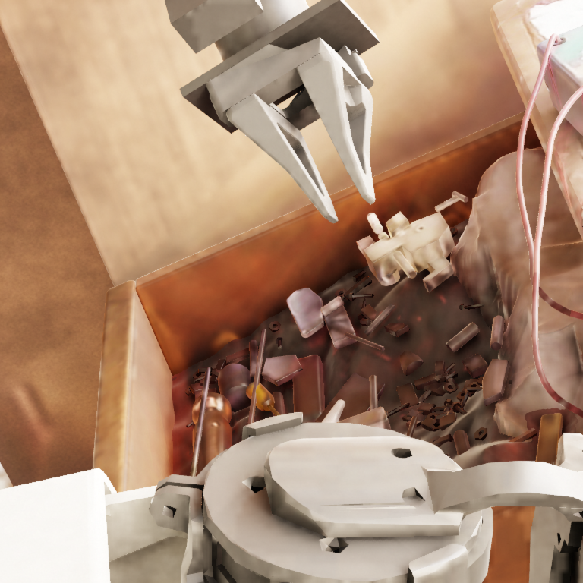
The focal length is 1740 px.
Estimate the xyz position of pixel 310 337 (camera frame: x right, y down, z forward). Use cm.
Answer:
(1.3, 3.1, 118.3)

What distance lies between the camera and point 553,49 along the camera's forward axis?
1.003 meters

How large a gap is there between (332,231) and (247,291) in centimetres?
7.6

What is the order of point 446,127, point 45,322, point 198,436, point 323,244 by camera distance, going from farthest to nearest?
point 45,322, point 446,127, point 323,244, point 198,436

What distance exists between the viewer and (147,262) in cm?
133.7

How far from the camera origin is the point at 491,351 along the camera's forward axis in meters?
1.106

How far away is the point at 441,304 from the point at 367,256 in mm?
58

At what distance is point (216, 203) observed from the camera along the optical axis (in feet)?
4.318

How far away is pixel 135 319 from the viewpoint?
118.8cm

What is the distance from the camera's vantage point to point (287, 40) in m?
0.951

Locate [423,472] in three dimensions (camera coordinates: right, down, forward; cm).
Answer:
(2.8, 3.9, 37.6)

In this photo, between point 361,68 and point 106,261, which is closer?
point 361,68

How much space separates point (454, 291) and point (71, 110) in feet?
1.080

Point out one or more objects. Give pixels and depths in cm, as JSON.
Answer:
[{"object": "cream plastic mechanism", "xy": [411, 241], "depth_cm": 113.9}, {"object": "small yellow screwdriver", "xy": [263, 401], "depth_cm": 114.1}]

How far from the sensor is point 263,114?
0.938 m

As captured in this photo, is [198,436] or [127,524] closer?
[127,524]

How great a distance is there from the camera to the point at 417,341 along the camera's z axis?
112.3cm

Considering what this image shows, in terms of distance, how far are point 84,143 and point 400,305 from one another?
0.291m
